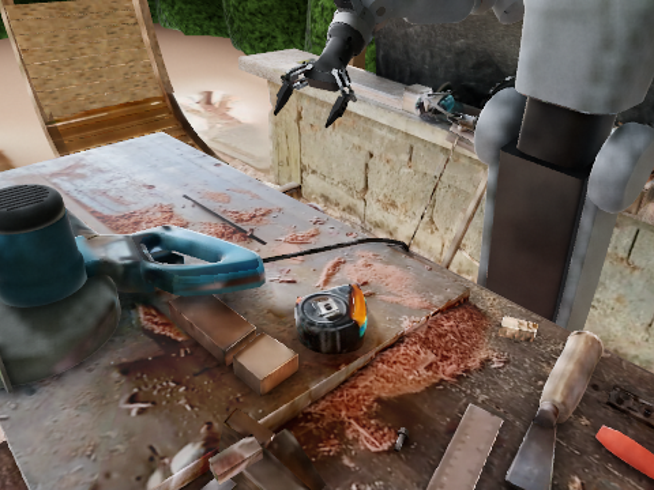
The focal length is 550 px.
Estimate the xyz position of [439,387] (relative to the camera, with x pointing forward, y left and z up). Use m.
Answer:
(0.609, -0.125, -0.158)

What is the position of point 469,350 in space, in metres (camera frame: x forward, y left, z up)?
(0.659, -0.172, -0.127)

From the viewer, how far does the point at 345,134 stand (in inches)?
95.08

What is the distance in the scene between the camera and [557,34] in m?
0.778

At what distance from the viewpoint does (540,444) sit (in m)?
0.527

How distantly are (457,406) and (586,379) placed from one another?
14.3 centimetres

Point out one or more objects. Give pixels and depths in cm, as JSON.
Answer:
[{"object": "blue circular saw", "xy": [40, 312], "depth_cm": 61.8}, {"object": "black tape measure", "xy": [345, 319], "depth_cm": 61.2}, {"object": "ruler", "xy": [457, 464], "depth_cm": 52.1}, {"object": "wood handled chisel", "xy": [570, 364], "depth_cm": 59.0}, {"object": "brown block", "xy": [200, 323], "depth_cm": 62.8}]

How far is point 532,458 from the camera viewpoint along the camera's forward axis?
0.516 meters

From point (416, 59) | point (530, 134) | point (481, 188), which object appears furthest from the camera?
point (416, 59)

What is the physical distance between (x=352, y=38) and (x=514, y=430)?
704 millimetres

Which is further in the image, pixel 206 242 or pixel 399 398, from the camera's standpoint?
pixel 206 242

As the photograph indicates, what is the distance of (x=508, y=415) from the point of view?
0.577 metres

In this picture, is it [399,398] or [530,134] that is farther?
[530,134]

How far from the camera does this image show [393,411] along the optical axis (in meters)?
0.579

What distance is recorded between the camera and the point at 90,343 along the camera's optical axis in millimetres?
604

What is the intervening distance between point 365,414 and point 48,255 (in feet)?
1.244

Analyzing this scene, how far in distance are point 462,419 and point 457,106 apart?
1.742 metres

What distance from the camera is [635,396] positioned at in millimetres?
596
